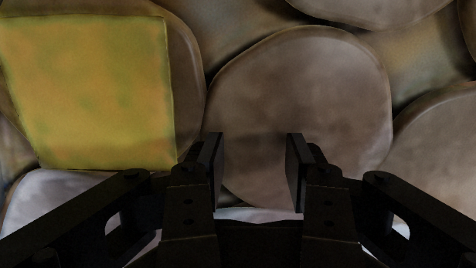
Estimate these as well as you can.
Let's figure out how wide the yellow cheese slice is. It measures about 74 mm.
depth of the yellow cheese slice That's 144 mm.
